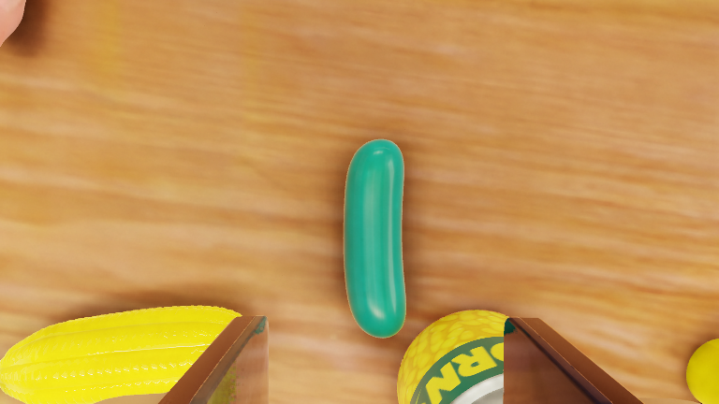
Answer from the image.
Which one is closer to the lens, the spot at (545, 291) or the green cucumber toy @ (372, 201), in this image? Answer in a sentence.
I'd say the green cucumber toy @ (372, 201).
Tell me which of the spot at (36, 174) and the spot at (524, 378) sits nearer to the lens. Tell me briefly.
The spot at (524, 378), by the look of it.
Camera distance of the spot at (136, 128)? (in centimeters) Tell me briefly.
Looks like 16.5 cm.
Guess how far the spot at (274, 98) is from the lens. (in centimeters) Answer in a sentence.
I'd say 16.5 cm.
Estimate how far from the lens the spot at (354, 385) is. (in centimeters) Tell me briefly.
17.4 cm from the camera.
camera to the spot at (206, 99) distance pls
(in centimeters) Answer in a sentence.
The depth is 16.5 cm.
